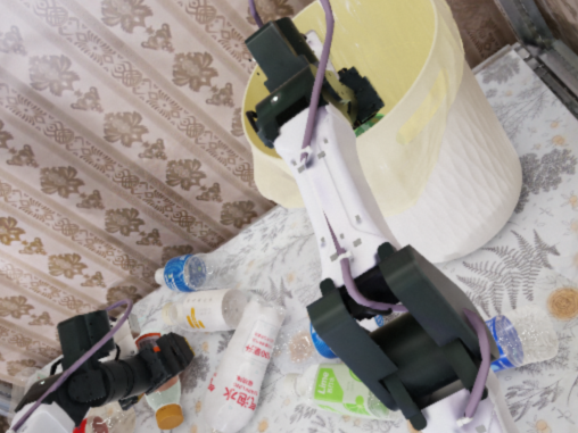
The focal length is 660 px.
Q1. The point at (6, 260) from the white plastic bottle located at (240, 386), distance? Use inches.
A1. 18.8 inches

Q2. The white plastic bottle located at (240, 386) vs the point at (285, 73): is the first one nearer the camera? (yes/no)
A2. No

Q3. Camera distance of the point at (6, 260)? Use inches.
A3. 43.8 inches

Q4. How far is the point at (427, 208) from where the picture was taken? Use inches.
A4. 30.5 inches

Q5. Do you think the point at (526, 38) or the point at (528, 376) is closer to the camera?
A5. The point at (528, 376)

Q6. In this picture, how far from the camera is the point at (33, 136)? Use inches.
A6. 37.6 inches

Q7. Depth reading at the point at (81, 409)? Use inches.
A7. 33.3 inches

